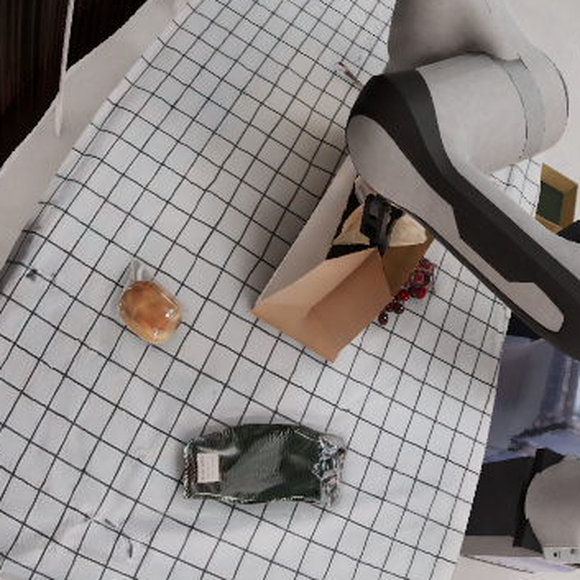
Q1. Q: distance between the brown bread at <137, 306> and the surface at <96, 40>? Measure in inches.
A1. around 37.7 inches

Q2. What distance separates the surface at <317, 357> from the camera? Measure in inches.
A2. around 36.0 inches

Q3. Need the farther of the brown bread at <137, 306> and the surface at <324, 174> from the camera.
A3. the surface at <324, 174>

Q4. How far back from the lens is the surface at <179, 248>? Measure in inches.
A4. around 35.3 inches

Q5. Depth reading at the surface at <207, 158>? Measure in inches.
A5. around 37.6 inches

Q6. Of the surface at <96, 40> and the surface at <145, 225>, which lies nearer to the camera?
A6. the surface at <145, 225>

